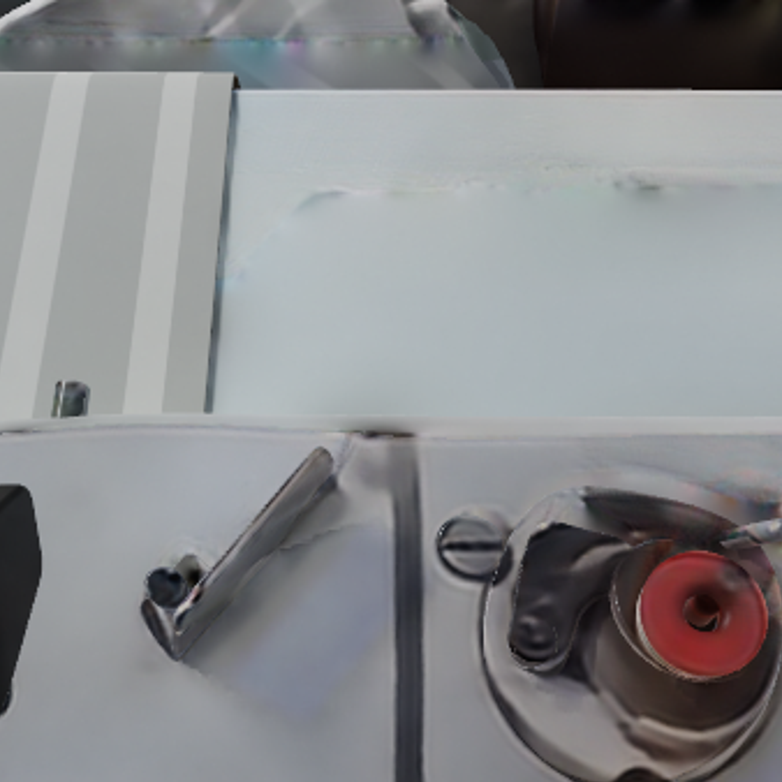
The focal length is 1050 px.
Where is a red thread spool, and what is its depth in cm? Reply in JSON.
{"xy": [750, 609], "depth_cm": 16.9}
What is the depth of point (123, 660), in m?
0.18
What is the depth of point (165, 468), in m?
0.20
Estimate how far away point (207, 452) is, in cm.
20.3
